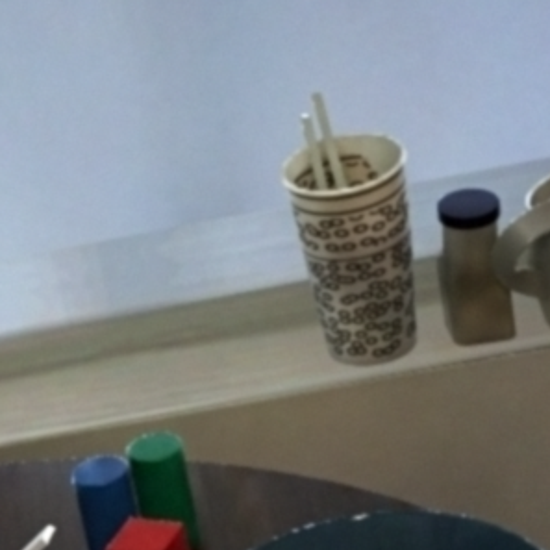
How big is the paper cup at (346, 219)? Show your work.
Actual size ≈ 16.5 cm
Endpoints: (340, 135), (359, 366)
Size in the image = √((359 − 340)² + (366 − 135)²) = 232 px
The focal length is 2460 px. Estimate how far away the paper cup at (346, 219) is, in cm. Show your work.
Distance from the camera = focal length × actual size / size in the image = 2460 × 16.5 / 232 = 175.0 cm
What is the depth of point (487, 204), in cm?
171.3
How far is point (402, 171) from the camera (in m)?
1.691
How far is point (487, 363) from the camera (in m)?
1.740
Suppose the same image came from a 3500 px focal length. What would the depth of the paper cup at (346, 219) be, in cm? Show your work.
Distance from the camera = focal length × actual size / size in the image = 3500 × 16.5 / 232 = 248.9 cm
